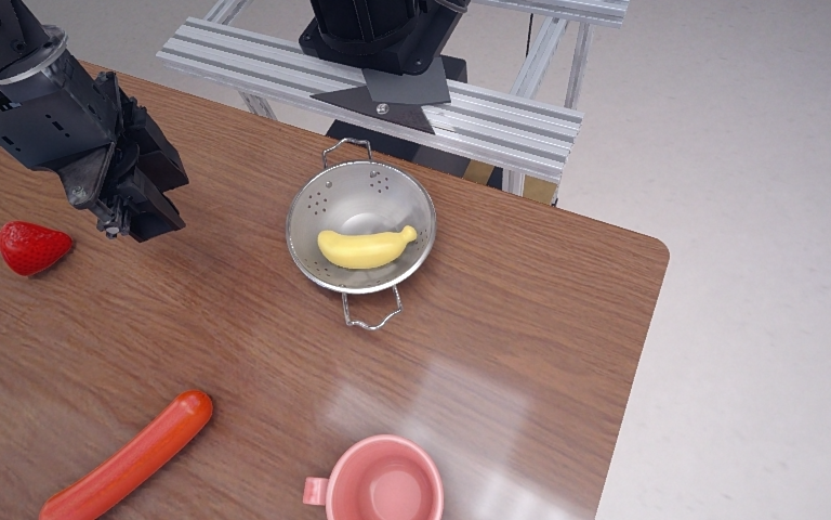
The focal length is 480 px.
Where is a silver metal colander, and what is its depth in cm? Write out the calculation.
Position in the image: (385, 208)
Opposite edges: (320, 284), (408, 173)
Size in pixels = √((408 − 320)² + (284 − 173)²) = 142 px
True size ≈ 9.9 cm
Distance = focal length × true size / size in pixels = 480 × 9.9 / 142 = 33.5 cm
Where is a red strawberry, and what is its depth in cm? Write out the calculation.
Position in the image: (28, 239)
Opposite edges: (24, 276), (39, 225)
Size in pixels = √((39 − 24)² + (276 − 225)²) = 53 px
True size ≈ 4.1 cm
Distance = focal length × true size / size in pixels = 480 × 4.1 / 53 = 37.1 cm
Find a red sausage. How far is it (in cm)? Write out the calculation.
Position in the image: (173, 431)
Opposite edges: (118, 450), (142, 481)
Size in pixels = √((142 − 118)² + (481 − 450)²) = 39 px
True size ≈ 2.5 cm
Distance = focal length × true size / size in pixels = 480 × 2.5 / 39 = 30.8 cm
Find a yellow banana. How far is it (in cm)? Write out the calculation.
Position in the image: (359, 258)
Opposite edges: (321, 251), (405, 245)
Size in pixels = √((405 − 321)² + (251 − 245)²) = 84 px
True size ≈ 5.9 cm
Distance = focal length × true size / size in pixels = 480 × 5.9 / 84 = 33.7 cm
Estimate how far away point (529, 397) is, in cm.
29.7
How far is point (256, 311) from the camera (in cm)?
34.8
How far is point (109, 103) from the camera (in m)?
0.247
